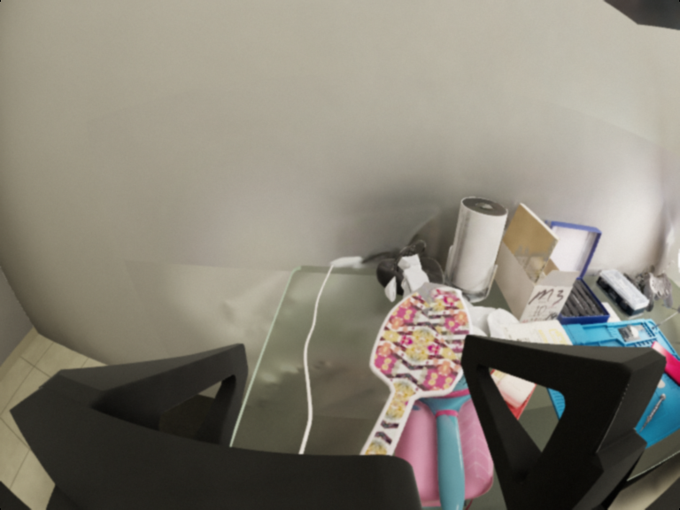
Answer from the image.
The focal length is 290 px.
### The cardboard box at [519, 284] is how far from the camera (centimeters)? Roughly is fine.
51 cm.

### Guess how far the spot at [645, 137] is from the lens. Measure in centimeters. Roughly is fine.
40 cm.

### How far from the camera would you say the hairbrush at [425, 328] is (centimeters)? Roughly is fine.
28 cm.

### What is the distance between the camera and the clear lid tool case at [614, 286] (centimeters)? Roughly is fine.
51 cm.

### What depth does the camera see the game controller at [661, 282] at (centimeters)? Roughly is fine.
46 cm.

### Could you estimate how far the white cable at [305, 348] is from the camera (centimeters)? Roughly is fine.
46 cm.

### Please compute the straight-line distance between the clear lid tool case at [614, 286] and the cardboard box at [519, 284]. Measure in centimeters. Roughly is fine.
35 cm.

